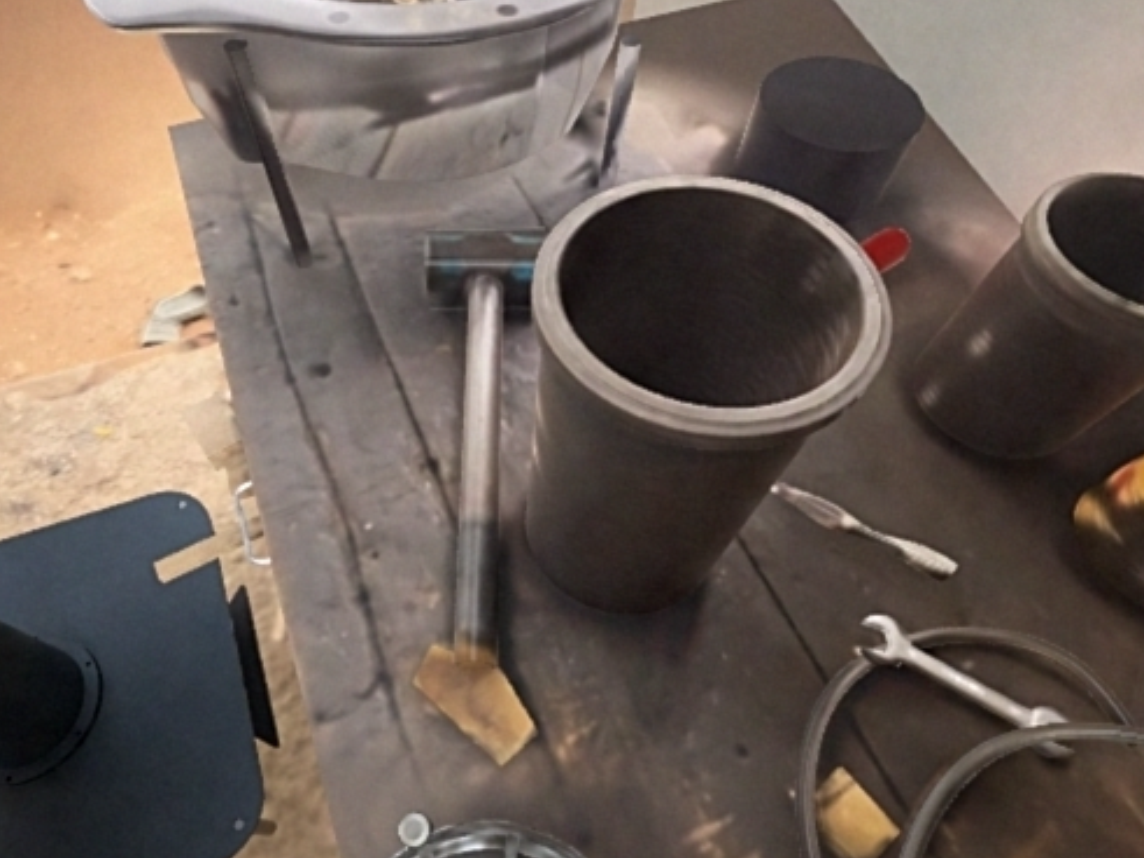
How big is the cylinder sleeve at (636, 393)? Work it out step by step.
Actual size ≈ 18.3 cm
Edge pixels: (526, 523), (800, 202)
Size in pixels = √((800 − 526)² + (523 − 202)²) = 422 px
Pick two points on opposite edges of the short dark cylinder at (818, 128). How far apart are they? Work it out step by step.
Actual size ≈ 11.2 cm
Edge pixels: (755, 101), (899, 163)
Size in pixels = √((899 − 755)² + (163 − 101)²) = 157 px
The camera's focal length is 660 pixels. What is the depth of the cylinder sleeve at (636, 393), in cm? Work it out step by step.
Distance = focal length × actual size / size in pixels = 660 × 18.3 / 422 = 28.6 cm
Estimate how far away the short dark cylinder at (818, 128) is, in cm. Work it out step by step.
Distance = focal length × actual size / size in pixels = 660 × 11.2 / 157 = 47.1 cm
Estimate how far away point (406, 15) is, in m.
0.32
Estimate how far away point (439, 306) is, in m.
0.46
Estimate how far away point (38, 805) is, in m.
0.79
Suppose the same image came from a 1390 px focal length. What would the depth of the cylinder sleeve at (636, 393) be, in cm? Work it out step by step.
Distance = focal length × actual size / size in pixels = 1390 × 18.3 / 422 = 60.3 cm
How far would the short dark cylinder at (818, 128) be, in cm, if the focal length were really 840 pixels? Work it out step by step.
Distance = focal length × actual size / size in pixels = 840 × 11.2 / 157 = 59.9 cm
